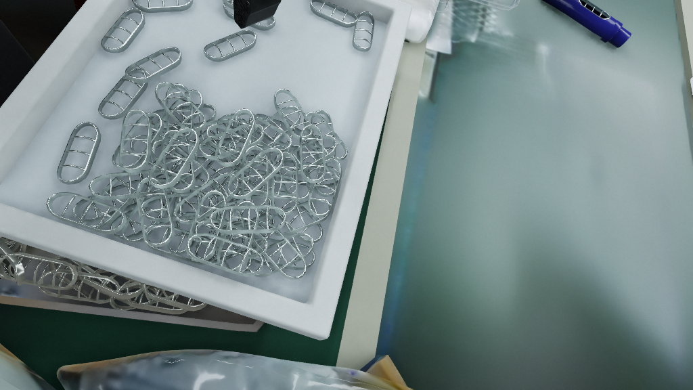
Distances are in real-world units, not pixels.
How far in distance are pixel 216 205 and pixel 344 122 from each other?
0.478ft

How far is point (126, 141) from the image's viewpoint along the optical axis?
0.301 m

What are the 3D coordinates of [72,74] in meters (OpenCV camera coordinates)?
(-0.233, -0.102, 0.320)

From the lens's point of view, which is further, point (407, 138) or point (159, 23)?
point (407, 138)

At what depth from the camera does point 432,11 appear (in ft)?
1.608

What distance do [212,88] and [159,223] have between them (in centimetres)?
14.0

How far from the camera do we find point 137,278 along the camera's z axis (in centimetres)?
26.5

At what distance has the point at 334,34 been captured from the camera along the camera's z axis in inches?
15.84

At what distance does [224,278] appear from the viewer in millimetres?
271

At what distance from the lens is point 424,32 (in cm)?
48.4

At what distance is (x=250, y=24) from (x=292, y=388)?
0.273 m

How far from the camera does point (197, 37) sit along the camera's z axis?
0.368 m

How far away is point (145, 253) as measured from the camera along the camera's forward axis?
0.266 m

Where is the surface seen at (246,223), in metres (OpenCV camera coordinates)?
(-0.079, 0.022, 0.300)

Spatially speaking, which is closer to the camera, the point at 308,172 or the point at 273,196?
the point at 273,196

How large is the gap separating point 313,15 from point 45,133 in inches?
10.70
